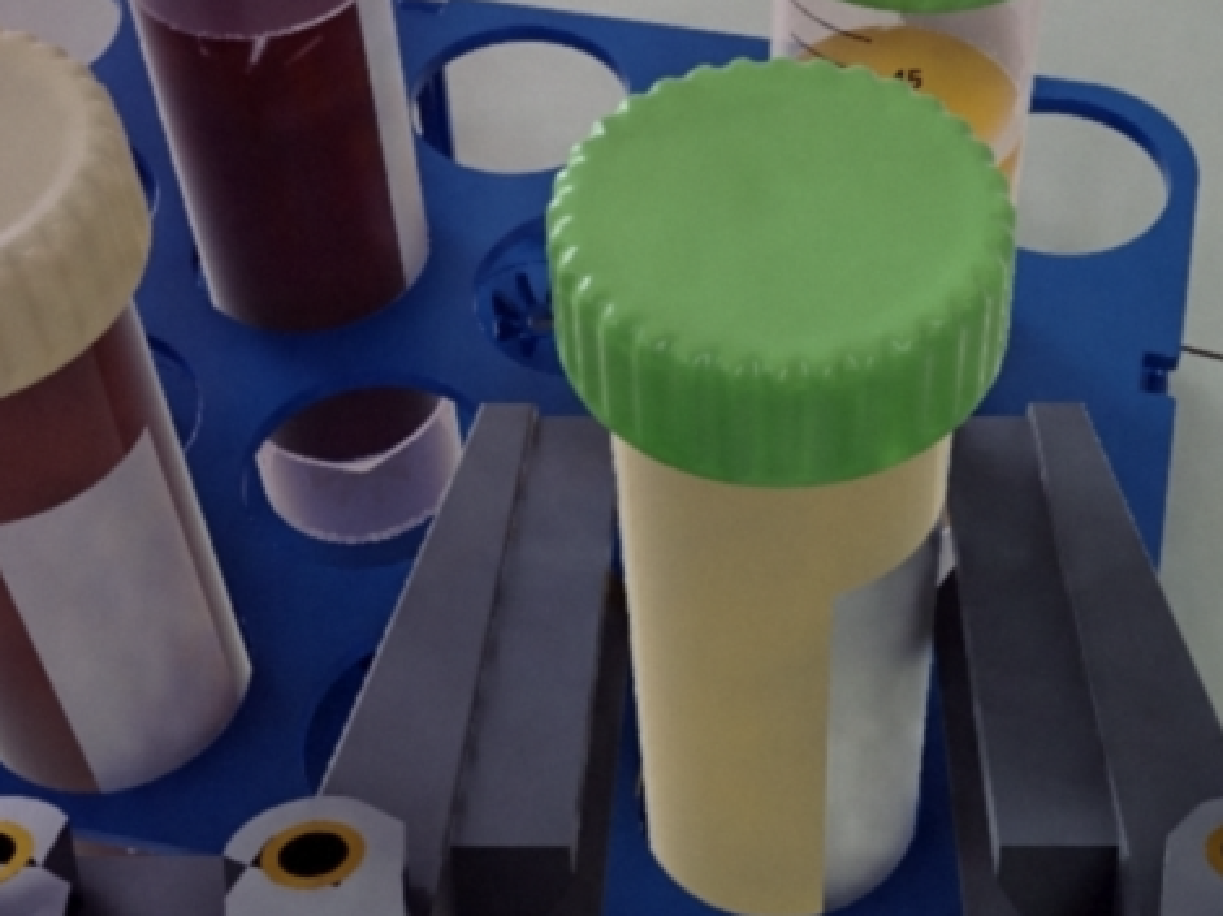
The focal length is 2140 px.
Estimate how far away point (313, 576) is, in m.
0.232
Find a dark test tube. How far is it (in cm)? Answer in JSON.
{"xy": [300, 160], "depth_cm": 23.4}
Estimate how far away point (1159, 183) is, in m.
0.339
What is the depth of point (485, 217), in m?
0.267
